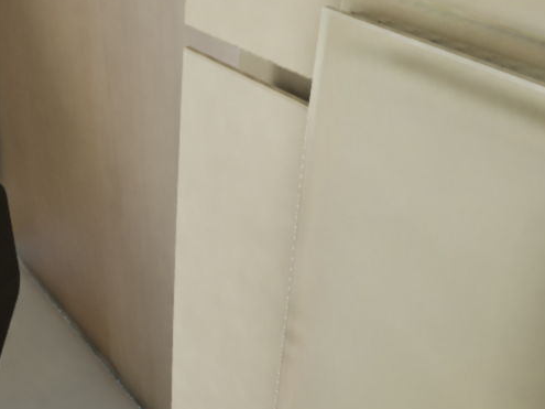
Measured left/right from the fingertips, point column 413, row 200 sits 1.8 cm to the right.
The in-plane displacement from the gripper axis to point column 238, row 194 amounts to 0.6 cm to the left and 2.4 cm down.
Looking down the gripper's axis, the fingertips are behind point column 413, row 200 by 1.2 cm.
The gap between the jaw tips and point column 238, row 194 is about 5.8 cm.
